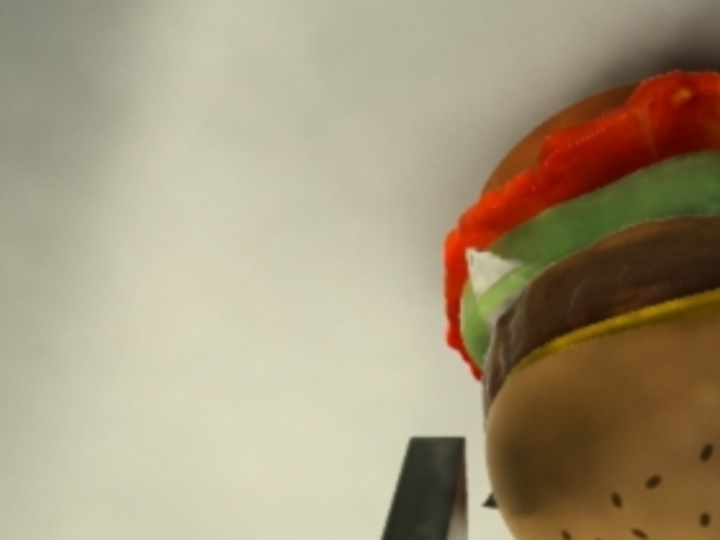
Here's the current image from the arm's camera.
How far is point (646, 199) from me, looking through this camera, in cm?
Around 16.0cm
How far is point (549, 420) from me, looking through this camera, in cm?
Around 15.2cm
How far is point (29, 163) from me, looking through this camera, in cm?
Around 20.0cm
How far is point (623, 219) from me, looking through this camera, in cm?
Around 16.0cm
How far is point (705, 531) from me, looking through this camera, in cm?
Around 14.6cm
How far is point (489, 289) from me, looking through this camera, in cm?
Around 17.5cm
